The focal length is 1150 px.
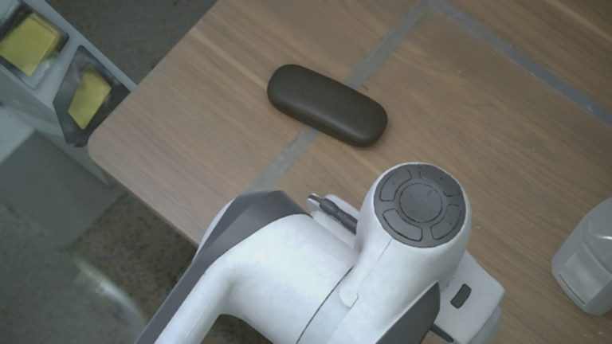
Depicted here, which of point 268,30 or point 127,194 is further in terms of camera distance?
point 127,194

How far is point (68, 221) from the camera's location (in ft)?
7.783

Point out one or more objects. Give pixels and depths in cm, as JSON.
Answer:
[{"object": "black case", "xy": [358, 114], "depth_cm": 146.5}]

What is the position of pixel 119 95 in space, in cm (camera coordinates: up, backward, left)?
(14.0, -211.1, 34.3)

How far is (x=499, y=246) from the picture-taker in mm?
1444

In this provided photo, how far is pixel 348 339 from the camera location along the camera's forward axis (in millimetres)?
840

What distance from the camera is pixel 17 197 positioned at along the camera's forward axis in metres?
2.390

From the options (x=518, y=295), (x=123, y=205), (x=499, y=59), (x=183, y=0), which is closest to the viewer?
(x=518, y=295)

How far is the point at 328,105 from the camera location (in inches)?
57.74

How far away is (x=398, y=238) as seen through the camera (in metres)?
0.828

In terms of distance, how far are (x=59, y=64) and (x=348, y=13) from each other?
2.586ft

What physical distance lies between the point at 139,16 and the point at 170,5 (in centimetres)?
7.1

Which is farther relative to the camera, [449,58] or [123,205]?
[123,205]

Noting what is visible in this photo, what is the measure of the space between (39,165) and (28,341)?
373 millimetres

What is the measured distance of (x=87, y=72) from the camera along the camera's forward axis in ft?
6.956

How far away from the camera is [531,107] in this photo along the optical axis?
1.506 m

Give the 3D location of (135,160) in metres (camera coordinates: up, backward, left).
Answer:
(0.015, -1.485, 0.221)

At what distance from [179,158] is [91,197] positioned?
950mm
